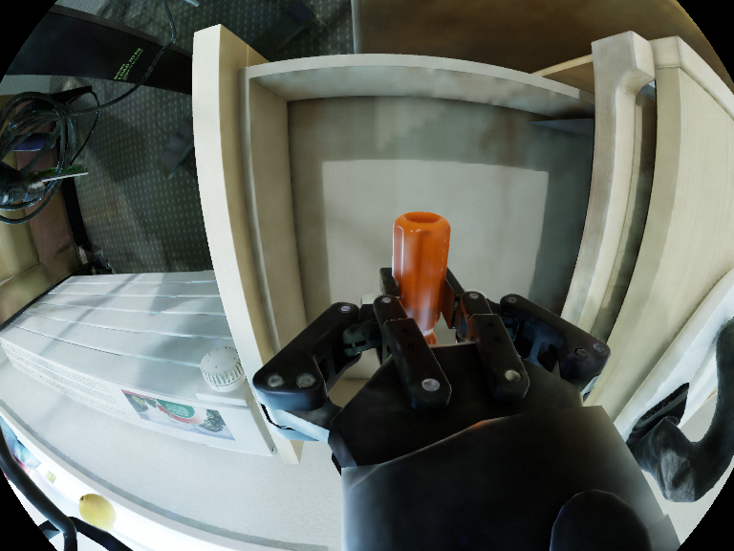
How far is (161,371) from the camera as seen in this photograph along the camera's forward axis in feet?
1.151

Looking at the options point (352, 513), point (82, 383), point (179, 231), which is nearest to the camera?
point (352, 513)

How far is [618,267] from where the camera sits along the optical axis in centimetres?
13.6

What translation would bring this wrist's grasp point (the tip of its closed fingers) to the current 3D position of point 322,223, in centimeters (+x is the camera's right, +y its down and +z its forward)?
(-7.1, -5.3, 9.1)

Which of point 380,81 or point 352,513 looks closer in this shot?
point 352,513

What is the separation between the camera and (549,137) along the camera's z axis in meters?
0.226

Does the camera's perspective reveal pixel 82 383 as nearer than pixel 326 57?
No

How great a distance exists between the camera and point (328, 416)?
3.09 inches

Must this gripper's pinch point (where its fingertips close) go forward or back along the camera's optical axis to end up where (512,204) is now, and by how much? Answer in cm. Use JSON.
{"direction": "forward", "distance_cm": 8.3}

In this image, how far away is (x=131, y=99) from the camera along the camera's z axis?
23.78 inches

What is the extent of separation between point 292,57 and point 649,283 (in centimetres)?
86.6

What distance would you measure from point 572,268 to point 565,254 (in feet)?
0.083

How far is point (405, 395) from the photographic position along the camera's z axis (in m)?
0.078

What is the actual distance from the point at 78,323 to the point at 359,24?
853mm

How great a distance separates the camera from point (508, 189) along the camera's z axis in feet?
0.822

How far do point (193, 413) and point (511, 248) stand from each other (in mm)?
462

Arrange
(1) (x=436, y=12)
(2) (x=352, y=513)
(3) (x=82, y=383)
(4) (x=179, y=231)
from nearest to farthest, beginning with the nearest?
1. (2) (x=352, y=513)
2. (1) (x=436, y=12)
3. (3) (x=82, y=383)
4. (4) (x=179, y=231)

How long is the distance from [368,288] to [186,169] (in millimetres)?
793

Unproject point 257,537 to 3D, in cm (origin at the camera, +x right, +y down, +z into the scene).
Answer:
(-14.2, 33.8, 23.9)

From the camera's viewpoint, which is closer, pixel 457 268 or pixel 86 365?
pixel 457 268

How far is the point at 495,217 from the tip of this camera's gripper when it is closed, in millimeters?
148

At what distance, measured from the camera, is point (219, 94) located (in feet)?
0.389

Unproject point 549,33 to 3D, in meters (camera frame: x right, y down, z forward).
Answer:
(0.212, -0.283, 0.197)

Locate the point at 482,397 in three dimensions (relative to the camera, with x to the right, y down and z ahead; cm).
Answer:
(3.4, 3.6, 7.5)

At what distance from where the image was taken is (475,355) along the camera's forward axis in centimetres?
9.3

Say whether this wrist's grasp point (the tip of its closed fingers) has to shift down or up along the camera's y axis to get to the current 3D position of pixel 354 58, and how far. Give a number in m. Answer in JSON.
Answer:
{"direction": "up", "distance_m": 0.128}

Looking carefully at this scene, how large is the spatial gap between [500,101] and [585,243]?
14.6cm
